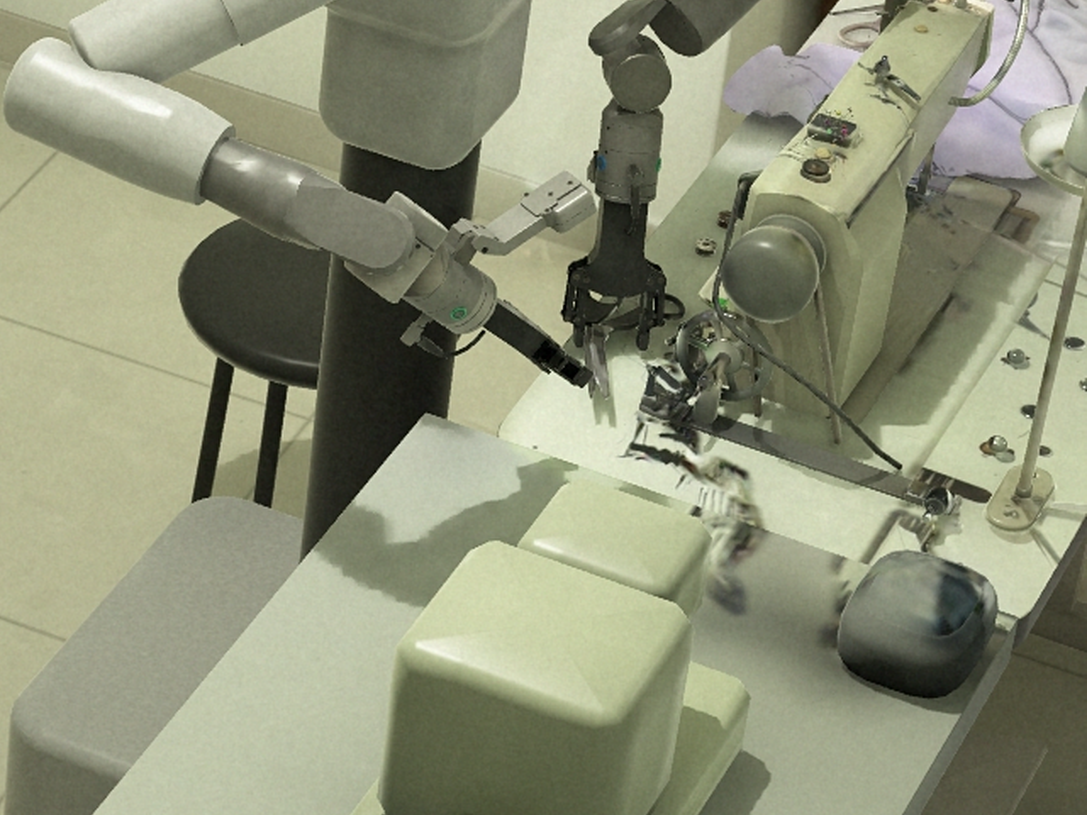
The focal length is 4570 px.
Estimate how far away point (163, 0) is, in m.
3.897
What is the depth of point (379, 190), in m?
4.266
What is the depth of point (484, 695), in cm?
342.7
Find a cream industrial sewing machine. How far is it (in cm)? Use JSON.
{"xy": [894, 287], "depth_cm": 442.0}
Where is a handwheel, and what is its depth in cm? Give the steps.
Position in the image: (780, 277)
Edge pixels: (736, 308), (815, 228)
Apparent size = sqrt((815 - 736)^2 + (308 - 228)^2) = 112 px
Real size: about 10.2 cm
Depth = focal length * real size / apparent size = 4570 * 10.2 / 112 = 416.2 cm
